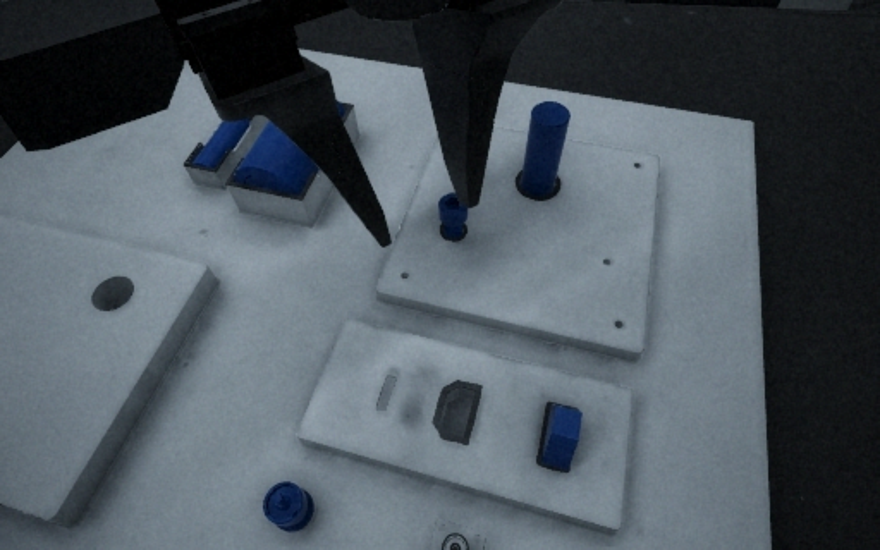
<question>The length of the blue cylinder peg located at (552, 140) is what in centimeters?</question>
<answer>about 4 cm</answer>
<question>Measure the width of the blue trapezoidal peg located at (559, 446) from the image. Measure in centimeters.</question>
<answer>about 1 cm</answer>
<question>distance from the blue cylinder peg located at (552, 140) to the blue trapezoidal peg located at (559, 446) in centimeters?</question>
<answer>about 12 cm</answer>
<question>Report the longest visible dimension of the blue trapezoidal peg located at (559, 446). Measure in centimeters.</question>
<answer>about 2 cm</answer>
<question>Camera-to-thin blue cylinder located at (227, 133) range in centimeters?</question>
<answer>about 27 cm</answer>
